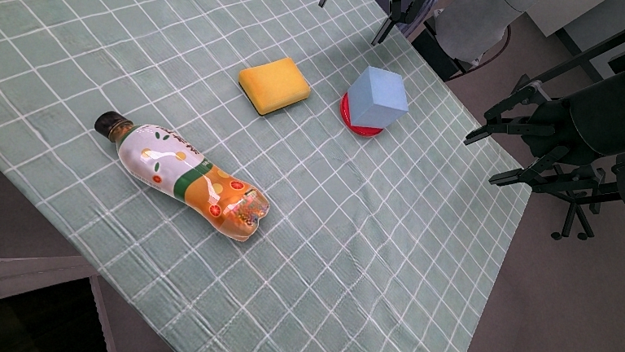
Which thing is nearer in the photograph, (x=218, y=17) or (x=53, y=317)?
(x=218, y=17)

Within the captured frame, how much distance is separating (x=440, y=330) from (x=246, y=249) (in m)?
0.345

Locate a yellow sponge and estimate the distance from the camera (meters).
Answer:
[269, 88], 0.365 meters

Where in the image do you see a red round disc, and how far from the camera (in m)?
[365, 134], 0.436 m

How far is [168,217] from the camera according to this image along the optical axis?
0.977ft

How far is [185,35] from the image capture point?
1.212 feet

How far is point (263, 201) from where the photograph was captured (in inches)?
11.33

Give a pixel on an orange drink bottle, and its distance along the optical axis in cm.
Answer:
(178, 175), 25.9 cm

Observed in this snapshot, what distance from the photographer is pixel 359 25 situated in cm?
52.7

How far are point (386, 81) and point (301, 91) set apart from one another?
0.138 m

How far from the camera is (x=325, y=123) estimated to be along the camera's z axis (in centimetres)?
41.9

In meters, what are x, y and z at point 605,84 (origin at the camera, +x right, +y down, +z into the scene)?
(0.279, -0.087, 0.230)

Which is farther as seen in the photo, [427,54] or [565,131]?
[427,54]

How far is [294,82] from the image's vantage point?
38.2 cm

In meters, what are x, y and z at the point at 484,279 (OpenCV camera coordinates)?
(0.330, 0.197, 0.463)

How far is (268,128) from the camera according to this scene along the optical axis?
38.0 centimetres

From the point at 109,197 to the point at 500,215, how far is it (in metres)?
0.697

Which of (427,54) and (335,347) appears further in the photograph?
(427,54)

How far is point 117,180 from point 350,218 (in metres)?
0.317

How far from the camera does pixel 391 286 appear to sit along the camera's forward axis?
38.4 cm

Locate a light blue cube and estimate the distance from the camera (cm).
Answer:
(371, 90), 37.5 cm
